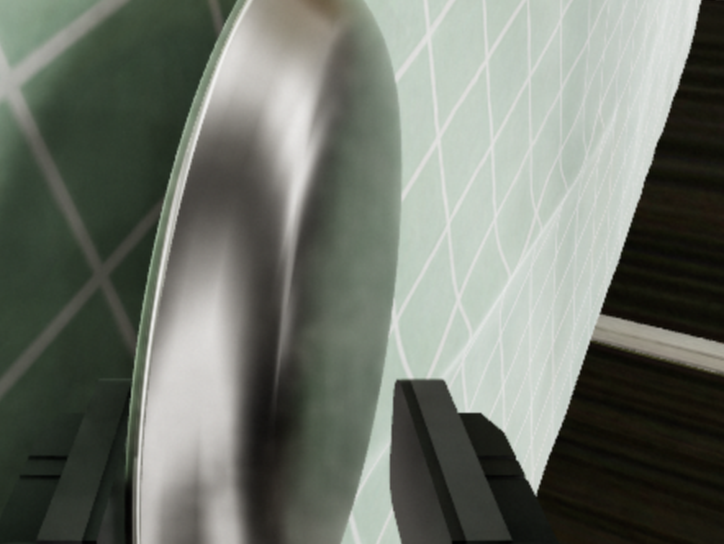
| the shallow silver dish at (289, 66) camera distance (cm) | 12 |
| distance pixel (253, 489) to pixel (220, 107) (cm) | 5 |
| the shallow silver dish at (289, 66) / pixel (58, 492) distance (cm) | 6 |
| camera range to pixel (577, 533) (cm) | 81 |
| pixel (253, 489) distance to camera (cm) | 12 |
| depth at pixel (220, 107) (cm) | 11 |
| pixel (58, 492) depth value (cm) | 10 |
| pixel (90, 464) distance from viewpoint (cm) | 10 |
